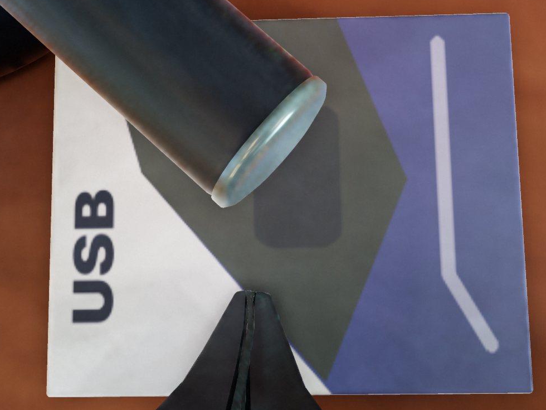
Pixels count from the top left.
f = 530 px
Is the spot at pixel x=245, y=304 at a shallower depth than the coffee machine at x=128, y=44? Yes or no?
No.
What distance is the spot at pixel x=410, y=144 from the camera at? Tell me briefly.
Approximately 12.9 centimetres.
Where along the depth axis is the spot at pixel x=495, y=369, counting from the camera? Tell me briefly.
Roughly 12.3 centimetres from the viewpoint.
